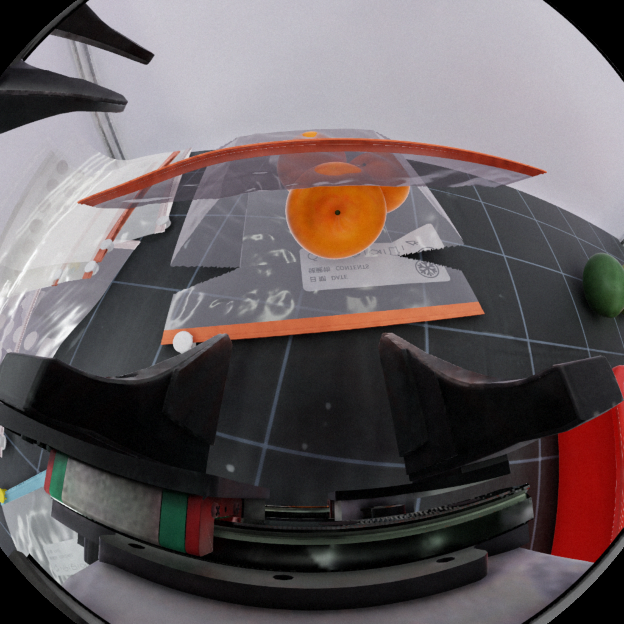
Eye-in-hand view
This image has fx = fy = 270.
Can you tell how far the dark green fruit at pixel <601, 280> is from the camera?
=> 17.6 cm.
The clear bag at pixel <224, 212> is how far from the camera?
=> 25.8 cm.
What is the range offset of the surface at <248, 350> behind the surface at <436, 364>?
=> 10.4 cm.
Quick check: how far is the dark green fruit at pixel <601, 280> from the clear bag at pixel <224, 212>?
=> 43.4 cm.
